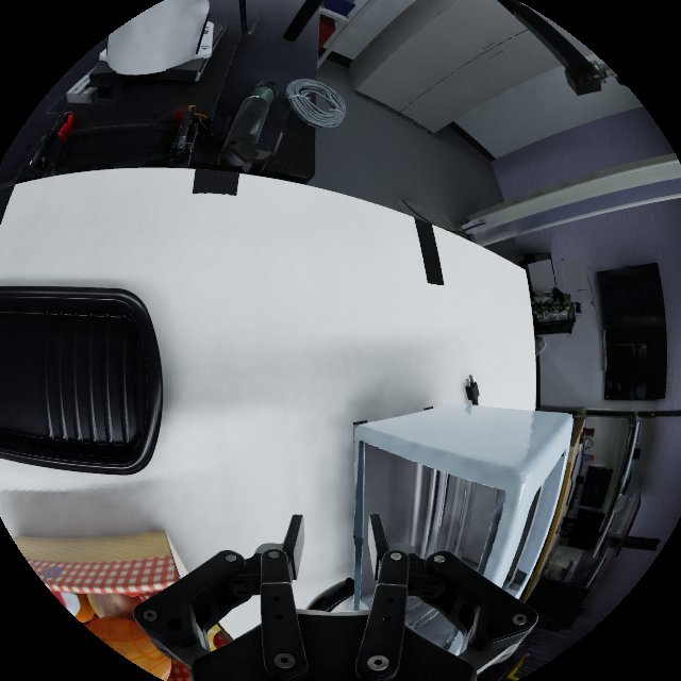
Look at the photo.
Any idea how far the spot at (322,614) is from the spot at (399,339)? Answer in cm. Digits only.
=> 31.4
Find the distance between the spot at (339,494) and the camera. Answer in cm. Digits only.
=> 28.2
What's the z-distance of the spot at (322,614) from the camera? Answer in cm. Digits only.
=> 5.6
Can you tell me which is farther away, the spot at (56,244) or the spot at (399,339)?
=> spot at (399,339)
